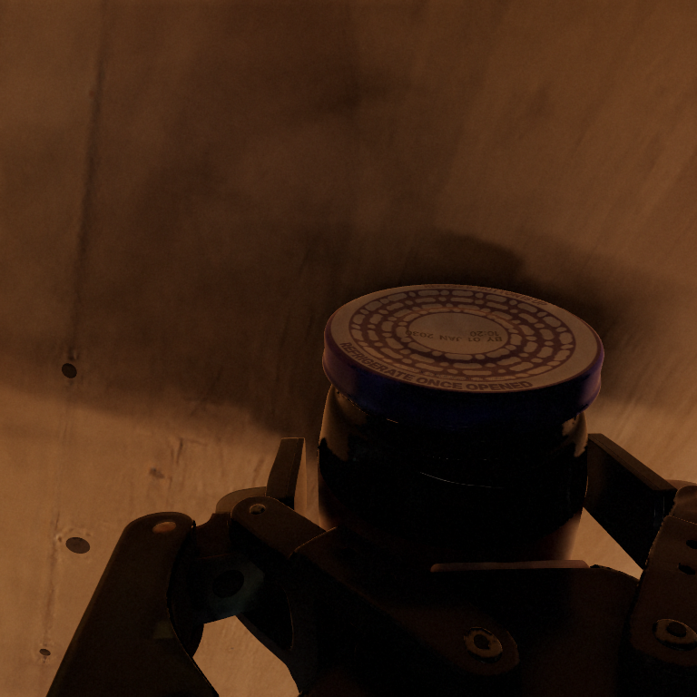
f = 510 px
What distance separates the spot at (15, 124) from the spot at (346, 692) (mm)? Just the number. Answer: 152
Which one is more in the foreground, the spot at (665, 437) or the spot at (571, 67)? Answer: spot at (571, 67)
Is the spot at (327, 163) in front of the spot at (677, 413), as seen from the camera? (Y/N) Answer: Y
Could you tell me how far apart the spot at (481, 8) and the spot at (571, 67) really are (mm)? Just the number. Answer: 28
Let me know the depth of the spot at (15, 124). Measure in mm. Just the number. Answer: 134
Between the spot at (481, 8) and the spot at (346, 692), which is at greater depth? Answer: spot at (481, 8)
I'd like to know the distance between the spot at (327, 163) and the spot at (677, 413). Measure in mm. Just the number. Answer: 149
